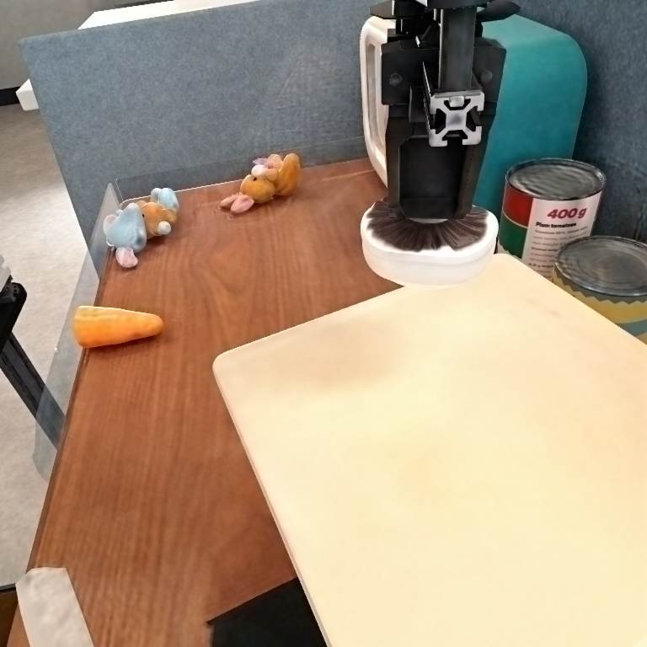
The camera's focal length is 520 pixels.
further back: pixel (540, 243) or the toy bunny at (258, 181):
toy bunny at (258, 181)
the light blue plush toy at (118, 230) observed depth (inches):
18.8
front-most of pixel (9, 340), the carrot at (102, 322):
carrot at (102, 322)
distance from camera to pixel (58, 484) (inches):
11.7
